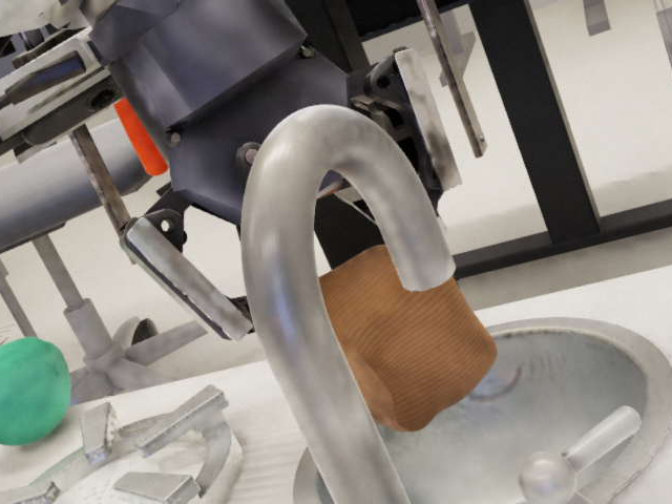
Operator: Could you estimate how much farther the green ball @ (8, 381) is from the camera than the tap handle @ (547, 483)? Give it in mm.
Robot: 296
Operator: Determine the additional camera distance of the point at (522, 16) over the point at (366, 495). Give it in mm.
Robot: 1171
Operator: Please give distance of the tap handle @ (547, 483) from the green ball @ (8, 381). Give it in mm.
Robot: 381
